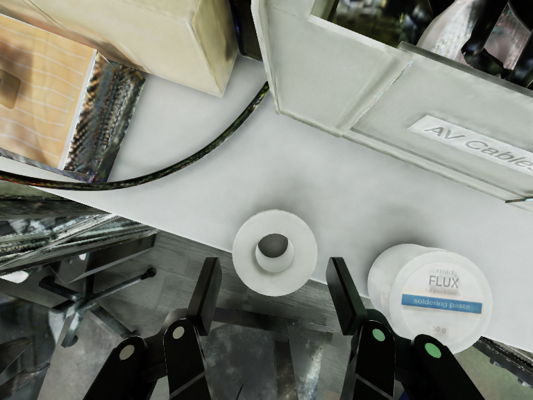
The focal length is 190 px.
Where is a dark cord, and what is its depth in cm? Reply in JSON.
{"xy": [14, 180], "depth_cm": 10.4}
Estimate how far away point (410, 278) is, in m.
0.116
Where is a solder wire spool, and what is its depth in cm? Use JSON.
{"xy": [258, 267], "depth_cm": 11.3}
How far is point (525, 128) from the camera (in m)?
0.069
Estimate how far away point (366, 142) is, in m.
0.108
